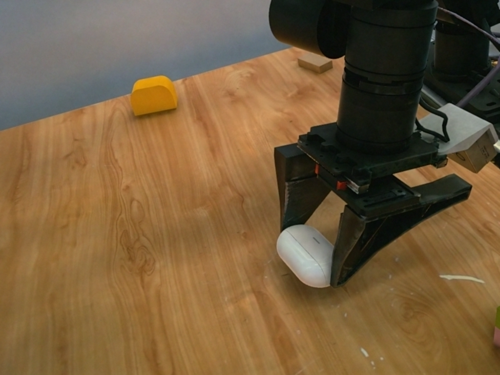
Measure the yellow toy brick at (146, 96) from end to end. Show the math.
Actual size ≈ 6.6 cm
Edges: (130, 100), (175, 91)
Size in pixels = √((175 − 130)² + (100 − 91)²) = 46 px
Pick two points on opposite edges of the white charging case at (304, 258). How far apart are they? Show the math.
Actual size ≈ 3.9 cm
Edges: (292, 271), (326, 238)
Size in pixels = √((326 − 292)² + (271 − 238)²) = 47 px
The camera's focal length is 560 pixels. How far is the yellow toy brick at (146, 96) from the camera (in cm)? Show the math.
Depth = focal length × actual size ÷ size in pixels = 560 × 6.6 ÷ 46 = 80.3 cm
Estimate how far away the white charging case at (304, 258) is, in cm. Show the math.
Depth = focal length × actual size ÷ size in pixels = 560 × 3.9 ÷ 47 = 46.5 cm
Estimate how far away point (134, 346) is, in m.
0.461
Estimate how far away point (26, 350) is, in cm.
48.0
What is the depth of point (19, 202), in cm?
67.5
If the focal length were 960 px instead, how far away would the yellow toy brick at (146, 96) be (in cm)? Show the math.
Depth = focal length × actual size ÷ size in pixels = 960 × 6.6 ÷ 46 = 137.7 cm
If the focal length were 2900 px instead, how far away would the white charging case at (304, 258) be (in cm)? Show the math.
Depth = focal length × actual size ÷ size in pixels = 2900 × 3.9 ÷ 47 = 240.6 cm
